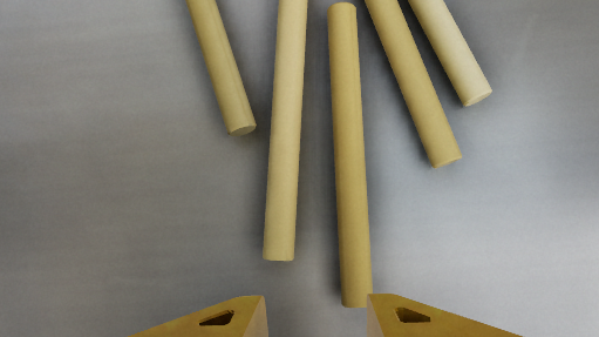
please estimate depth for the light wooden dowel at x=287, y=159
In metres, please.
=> The light wooden dowel at x=287, y=159 sits about 0.139 m away.
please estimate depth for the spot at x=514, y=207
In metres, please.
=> The spot at x=514, y=207 sits about 0.139 m away.
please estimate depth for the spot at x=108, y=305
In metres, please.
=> The spot at x=108, y=305 sits about 0.148 m away.
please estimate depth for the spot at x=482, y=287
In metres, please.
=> The spot at x=482, y=287 sits about 0.137 m away.
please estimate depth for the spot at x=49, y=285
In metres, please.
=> The spot at x=49, y=285 sits about 0.151 m away.
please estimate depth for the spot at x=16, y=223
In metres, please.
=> The spot at x=16, y=223 sits about 0.156 m away.
